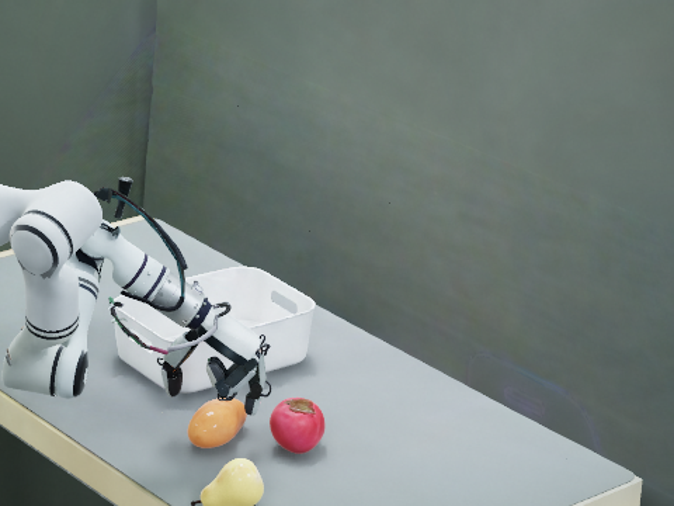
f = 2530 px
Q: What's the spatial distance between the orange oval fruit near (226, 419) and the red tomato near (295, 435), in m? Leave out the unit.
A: 0.10
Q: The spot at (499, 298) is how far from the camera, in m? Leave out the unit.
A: 4.07
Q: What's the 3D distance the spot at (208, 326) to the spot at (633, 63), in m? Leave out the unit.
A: 0.75
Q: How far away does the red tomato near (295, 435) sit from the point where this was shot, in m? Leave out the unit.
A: 3.61
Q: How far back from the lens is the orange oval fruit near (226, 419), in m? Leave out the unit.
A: 3.64
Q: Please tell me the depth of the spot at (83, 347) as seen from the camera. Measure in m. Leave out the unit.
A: 3.42
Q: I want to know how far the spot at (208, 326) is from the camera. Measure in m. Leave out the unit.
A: 3.55
